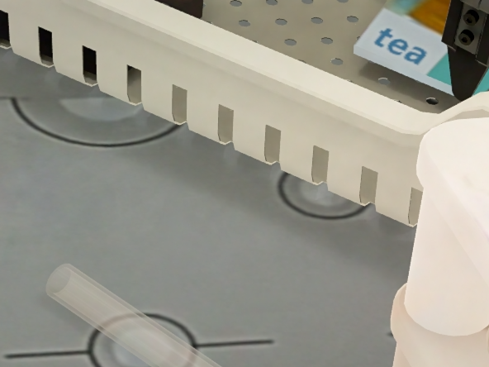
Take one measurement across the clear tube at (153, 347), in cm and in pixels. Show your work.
Actual size: about 1.3 cm
Edges: (144, 362), (166, 329)
Size in pixels = sqrt((166 - 144)^2 + (362 - 329)^2) = 40 px
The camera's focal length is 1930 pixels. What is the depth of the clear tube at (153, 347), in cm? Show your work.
Distance from the camera = focal length * actual size / size in pixels = 1930 * 1.3 / 40 = 62.7 cm
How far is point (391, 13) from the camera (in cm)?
79.7
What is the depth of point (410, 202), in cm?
72.5
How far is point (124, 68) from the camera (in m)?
0.729
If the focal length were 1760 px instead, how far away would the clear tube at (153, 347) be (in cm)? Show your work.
Distance from the camera = focal length * actual size / size in pixels = 1760 * 1.3 / 40 = 57.2 cm
